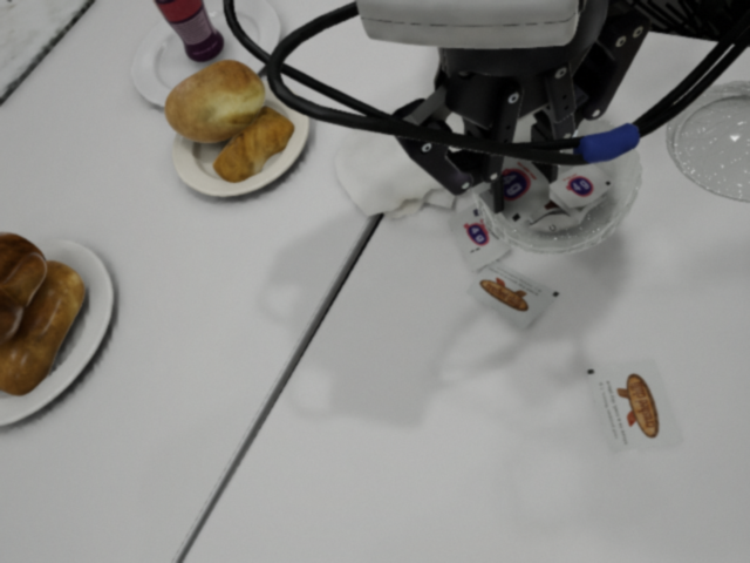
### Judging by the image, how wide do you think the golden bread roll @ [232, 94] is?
68 millimeters.

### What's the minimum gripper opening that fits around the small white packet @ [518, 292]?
39 millimeters.

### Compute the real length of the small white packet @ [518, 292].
58 millimeters.

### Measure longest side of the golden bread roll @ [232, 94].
103 millimeters.

